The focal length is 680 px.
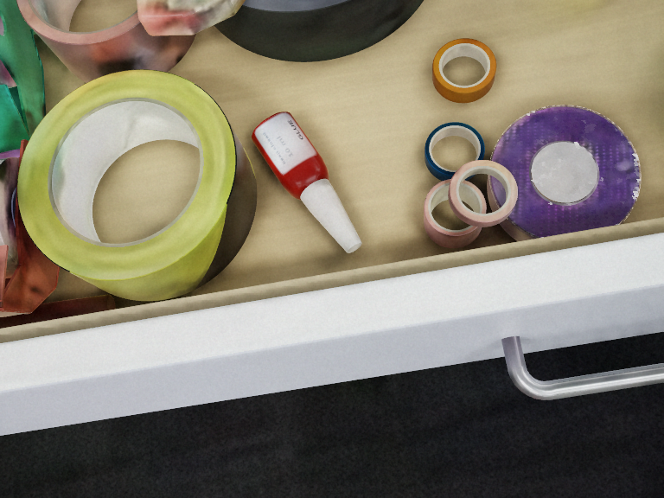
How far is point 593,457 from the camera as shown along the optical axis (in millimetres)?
989

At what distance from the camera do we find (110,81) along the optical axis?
0.359m

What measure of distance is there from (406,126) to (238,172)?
0.103m

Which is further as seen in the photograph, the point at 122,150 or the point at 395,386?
the point at 395,386

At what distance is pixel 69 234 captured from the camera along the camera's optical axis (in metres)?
0.336

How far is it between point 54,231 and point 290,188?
0.393ft

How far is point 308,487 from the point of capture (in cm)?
102.4

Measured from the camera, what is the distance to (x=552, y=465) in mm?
992

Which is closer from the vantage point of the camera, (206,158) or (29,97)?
(206,158)

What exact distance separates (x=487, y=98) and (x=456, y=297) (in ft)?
0.572

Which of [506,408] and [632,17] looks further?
[506,408]

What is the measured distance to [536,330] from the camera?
0.299 metres

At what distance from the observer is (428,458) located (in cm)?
101.6

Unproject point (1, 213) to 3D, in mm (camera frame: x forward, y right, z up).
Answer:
(333, -161, 17)

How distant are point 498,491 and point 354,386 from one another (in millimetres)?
258

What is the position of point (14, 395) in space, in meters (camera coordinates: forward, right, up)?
(0.268, -0.124, -0.057)

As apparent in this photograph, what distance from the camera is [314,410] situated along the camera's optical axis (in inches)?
41.59

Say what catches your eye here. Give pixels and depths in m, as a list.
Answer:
- yellow green tape [86, 119]: 0.355 m
- small pale pink tape [495, 217]: 0.332 m
- small orange tape [473, 90]: 0.372 m
- small blue tape [452, 130]: 0.372 m
- red glue bottle [309, 167]: 0.359 m
